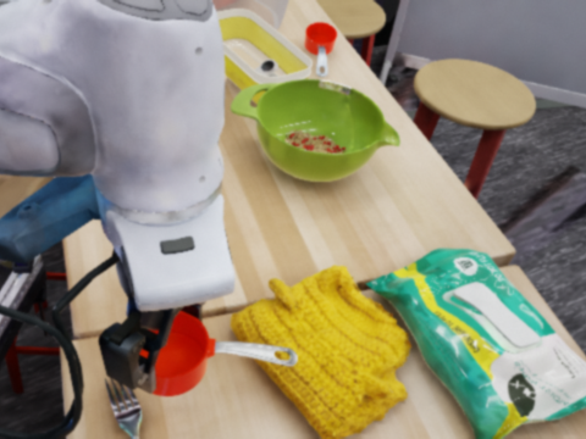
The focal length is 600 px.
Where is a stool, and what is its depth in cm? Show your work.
Pixel: (477, 82)
Edge pixels: (413, 84), (501, 142)
Apparent span = √((501 - 413)² + (142 - 84)²) = 105 px
True span ≈ 29.2 cm
Distance = focal length · true span / apparent span = 600 · 29.2 / 105 = 166.9 cm
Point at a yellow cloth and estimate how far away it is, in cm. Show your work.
Pixel: (349, 389)
Edge pixels: (273, 278), (387, 412)
Apparent span = √((387 - 273)² + (412 - 278)²) = 176 px
True span ≈ 18.4 cm
Distance = focal length · true span / apparent span = 600 · 18.4 / 176 = 62.7 cm
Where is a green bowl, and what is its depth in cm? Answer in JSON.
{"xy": [303, 107], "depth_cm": 96.2}
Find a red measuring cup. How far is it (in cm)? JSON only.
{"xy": [183, 340], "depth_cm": 58.6}
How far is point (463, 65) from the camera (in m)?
1.824
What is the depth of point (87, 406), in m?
0.622
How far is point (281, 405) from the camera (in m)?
0.640
